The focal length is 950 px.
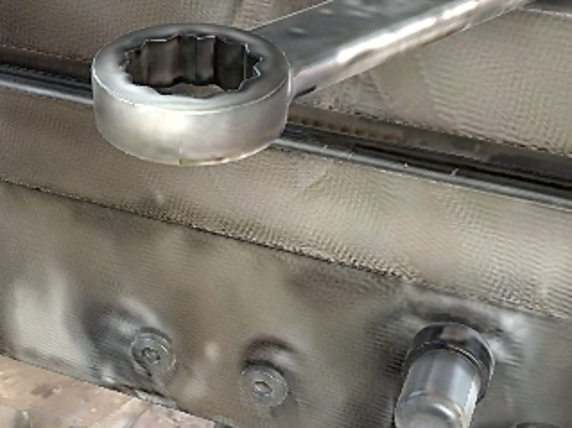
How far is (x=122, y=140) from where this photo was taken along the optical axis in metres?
0.14

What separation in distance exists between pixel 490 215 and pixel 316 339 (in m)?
0.07

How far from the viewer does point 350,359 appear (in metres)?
0.26

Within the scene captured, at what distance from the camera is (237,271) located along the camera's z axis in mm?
261

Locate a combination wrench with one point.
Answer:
(359, 27)

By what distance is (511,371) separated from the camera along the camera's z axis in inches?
9.77

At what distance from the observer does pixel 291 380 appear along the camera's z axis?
276mm

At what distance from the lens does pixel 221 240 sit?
25.7cm

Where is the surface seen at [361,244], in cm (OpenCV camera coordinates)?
(1.9, 0.8, 24.1)

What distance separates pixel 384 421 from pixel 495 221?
7.7cm

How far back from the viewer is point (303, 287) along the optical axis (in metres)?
0.26

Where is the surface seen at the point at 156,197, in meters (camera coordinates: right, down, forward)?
(-0.035, -0.004, 0.255)

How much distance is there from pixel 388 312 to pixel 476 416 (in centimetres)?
3.9

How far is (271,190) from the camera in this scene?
0.792ft

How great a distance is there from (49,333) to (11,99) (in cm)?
8.5
